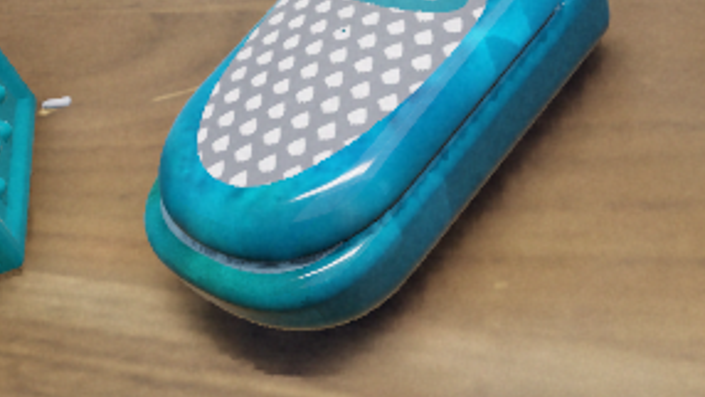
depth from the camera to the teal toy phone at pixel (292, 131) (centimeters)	19.1
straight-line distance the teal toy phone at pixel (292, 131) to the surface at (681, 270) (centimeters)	6.5
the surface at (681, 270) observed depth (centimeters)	18.9
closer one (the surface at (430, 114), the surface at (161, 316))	surface at (430, 114)
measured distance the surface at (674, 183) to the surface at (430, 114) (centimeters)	4.4
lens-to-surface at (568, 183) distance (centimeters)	20.7
